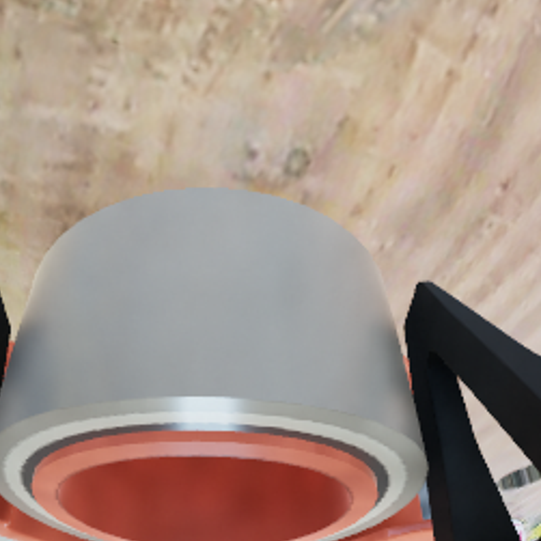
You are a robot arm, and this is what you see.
### Check: the tape dispenser at pixel (162,315) nearer than 5.3 centimeters to camera?
nope

### Please determine how far apart the spot at pixel (192,453) and the tape dispenser at pixel (162,315) are.
2.3 centimeters

### Tell me how far into the scene the spot at pixel (240,255) sits, measured from the camera.
9.8 centimeters

### Estimate the distance between the camera and the spot at pixel (61,496).
10.6 centimeters

